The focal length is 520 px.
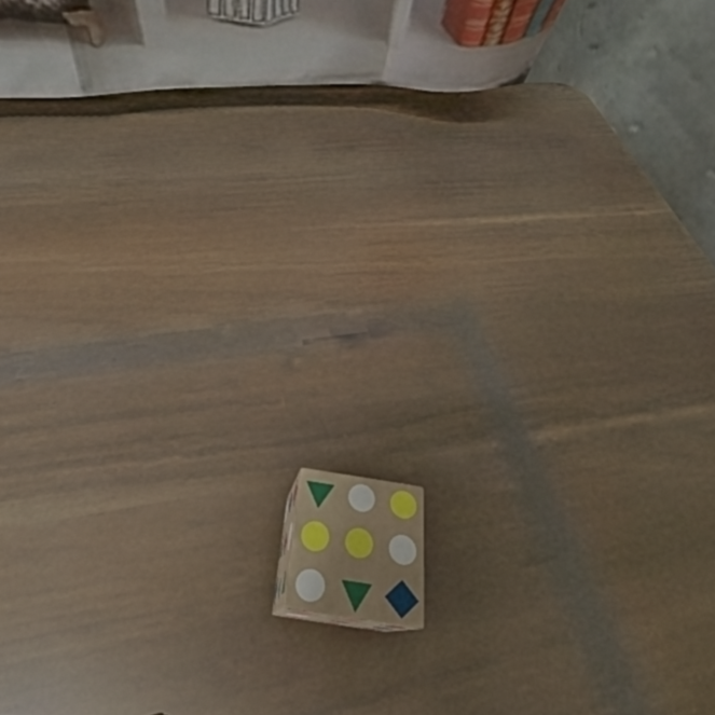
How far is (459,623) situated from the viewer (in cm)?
27.1

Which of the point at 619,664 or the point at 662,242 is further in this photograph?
the point at 662,242

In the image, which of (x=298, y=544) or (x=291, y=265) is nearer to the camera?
(x=298, y=544)

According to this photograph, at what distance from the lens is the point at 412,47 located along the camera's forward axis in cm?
38.7

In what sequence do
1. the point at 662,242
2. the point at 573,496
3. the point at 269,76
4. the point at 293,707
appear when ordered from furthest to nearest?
the point at 662,242, the point at 269,76, the point at 573,496, the point at 293,707

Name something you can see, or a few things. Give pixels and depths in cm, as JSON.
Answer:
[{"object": "wooden cube", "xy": [331, 551], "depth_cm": 21.7}]

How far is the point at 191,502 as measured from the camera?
265mm

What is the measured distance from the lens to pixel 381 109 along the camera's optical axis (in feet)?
1.50

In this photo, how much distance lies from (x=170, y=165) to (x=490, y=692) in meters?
0.38

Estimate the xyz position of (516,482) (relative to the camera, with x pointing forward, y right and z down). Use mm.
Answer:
(315, 88, 71)

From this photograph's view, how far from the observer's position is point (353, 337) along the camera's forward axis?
337 millimetres

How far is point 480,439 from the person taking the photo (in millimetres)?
323

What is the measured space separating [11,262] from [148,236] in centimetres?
8.7

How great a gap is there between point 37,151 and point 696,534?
49.6cm

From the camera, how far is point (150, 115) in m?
0.39

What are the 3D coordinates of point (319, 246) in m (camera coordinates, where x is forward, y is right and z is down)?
(0.366, -0.029, -0.080)

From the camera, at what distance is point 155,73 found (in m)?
0.36

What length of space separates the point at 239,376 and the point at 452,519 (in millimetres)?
144
